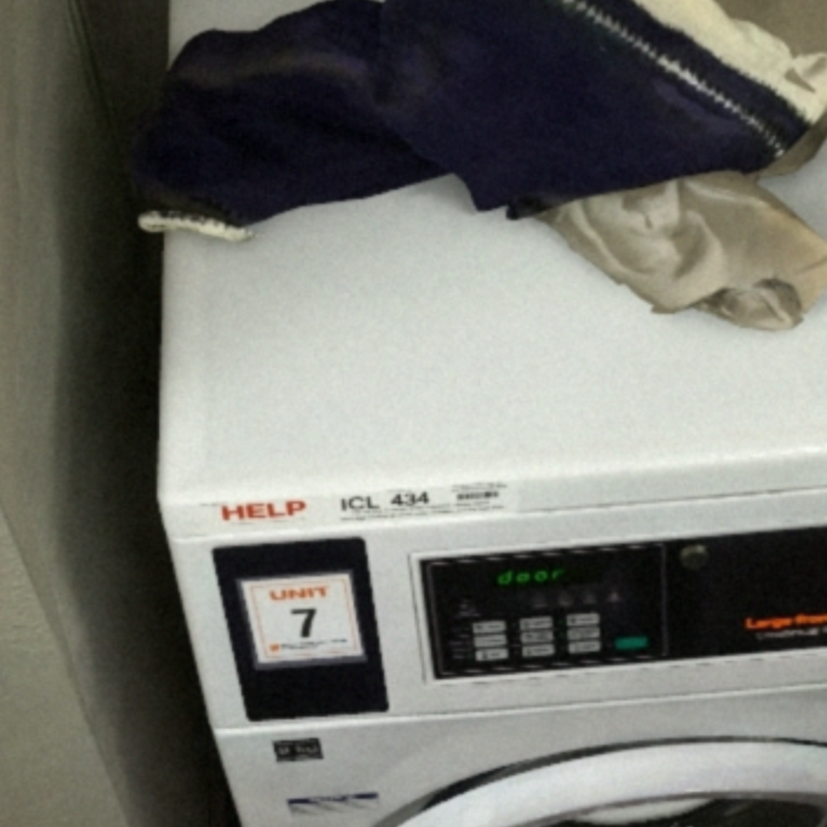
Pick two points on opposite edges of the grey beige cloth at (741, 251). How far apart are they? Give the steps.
Actual span ~ 12.3 cm
Edges: (706, 173), (777, 329)
Apparent span = sqrt((777 - 706)**2 + (329 - 173)**2) = 171 px
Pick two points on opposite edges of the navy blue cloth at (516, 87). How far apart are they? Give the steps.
Actual span ~ 48.7 cm
Edges: (129, 164), (775, 36)
Apparent span = sqrt((775 - 129)**2 + (164 - 36)**2) = 659 px
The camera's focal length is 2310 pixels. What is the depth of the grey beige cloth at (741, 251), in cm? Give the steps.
Distance = focal length * actual span / apparent span = 2310 * 12.3 / 171 = 166.2 cm
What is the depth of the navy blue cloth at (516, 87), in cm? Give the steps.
Distance = focal length * actual span / apparent span = 2310 * 48.7 / 659 = 170.7 cm
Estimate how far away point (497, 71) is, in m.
1.639
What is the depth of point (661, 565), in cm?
164.3
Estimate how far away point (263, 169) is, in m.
1.709
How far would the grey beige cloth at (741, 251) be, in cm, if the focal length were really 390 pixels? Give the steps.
Distance = focal length * actual span / apparent span = 390 * 12.3 / 171 = 28.1 cm
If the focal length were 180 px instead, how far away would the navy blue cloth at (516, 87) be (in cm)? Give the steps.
Distance = focal length * actual span / apparent span = 180 * 48.7 / 659 = 13.3 cm
